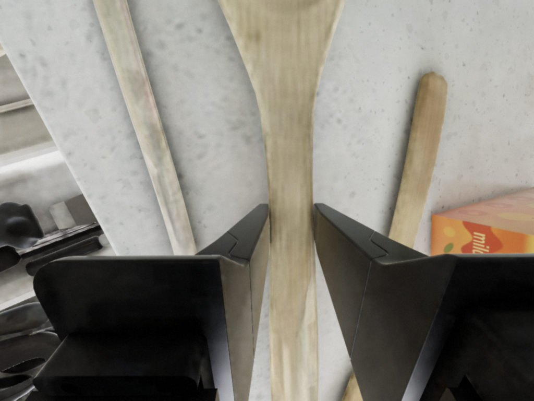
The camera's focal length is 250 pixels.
Looking at the gripper, is the wooden spatula seen at <406, 202> off to its left or its right? Answer in a sentence. Answer: In this image, the wooden spatula seen at <406, 202> sits on the gripper's right.
How far ahead of the fingertips is the wooden spatula seen at <406, 202>, measured along the gripper's pointing direction, in mm? Answer in a sentence. Answer: The forward distance from the fingertips along the gripper's pointing direction to the wooden spatula seen at <406, 202> is 45 mm.
